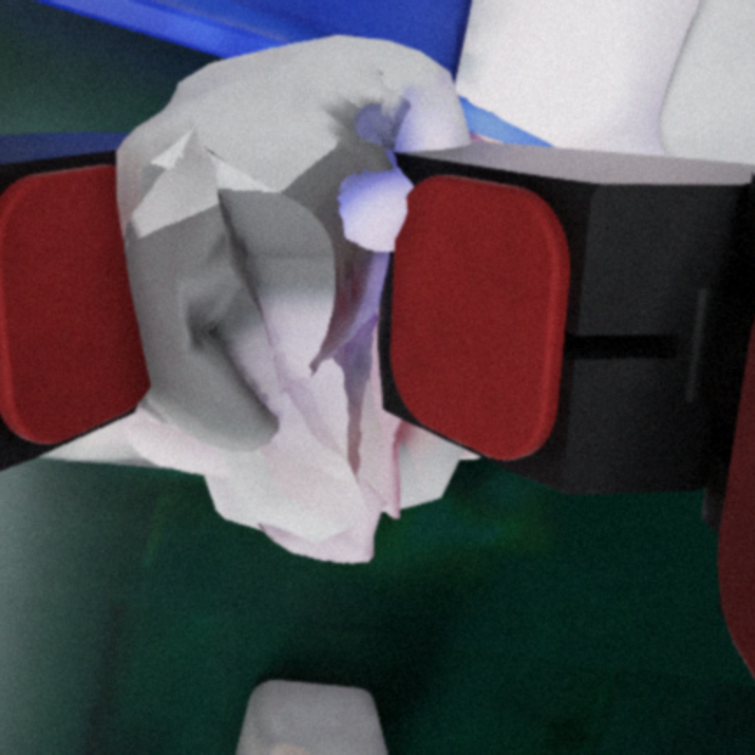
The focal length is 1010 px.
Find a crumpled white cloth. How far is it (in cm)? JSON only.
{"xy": [296, 287], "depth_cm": 13.4}
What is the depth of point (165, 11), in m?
0.247
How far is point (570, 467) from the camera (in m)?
0.122
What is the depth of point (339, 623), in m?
0.377
